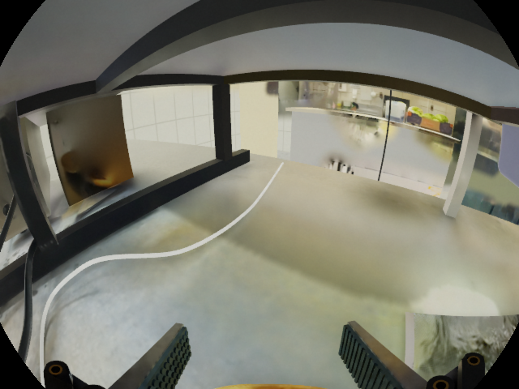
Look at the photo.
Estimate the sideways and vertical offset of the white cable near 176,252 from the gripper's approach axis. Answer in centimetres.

left 8.8cm; up 3.4cm

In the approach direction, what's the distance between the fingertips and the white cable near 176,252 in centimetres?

8.1cm

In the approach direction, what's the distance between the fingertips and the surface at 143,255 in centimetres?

6.1cm

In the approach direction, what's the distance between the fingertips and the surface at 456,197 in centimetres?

12.3cm

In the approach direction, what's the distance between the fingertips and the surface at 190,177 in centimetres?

22.0cm

